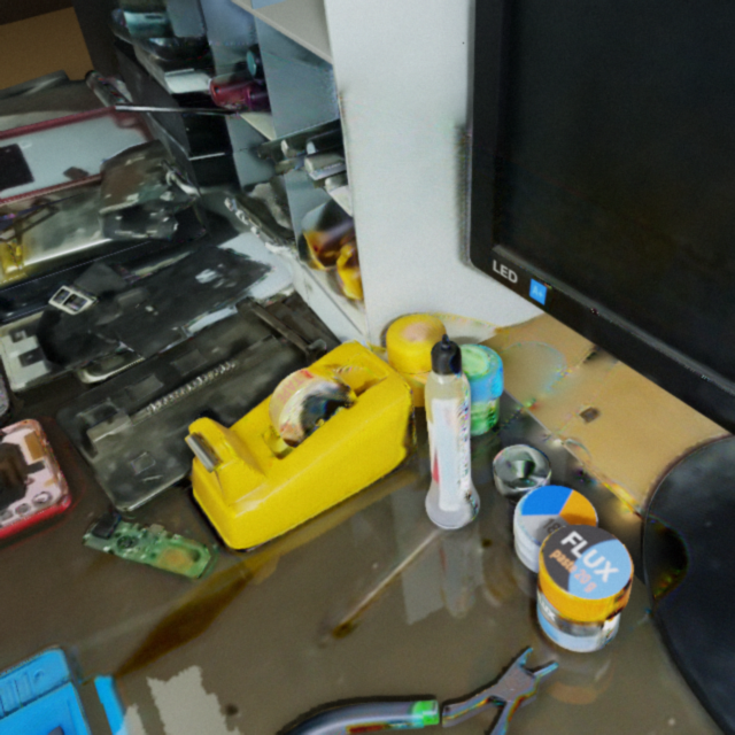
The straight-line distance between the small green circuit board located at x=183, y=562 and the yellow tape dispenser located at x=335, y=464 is 8.0 centimeters.
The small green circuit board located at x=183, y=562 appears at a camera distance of 35.5 centimeters.
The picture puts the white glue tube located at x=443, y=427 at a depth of 31.9 centimeters.
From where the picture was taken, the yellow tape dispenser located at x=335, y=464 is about 36.7 centimeters away.
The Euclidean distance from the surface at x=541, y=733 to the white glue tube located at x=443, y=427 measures 11.6 centimeters.
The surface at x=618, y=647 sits 30.8 centimeters from the camera.
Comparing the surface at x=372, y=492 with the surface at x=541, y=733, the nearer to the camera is the surface at x=541, y=733.
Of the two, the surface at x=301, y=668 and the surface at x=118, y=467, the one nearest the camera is the surface at x=301, y=668.
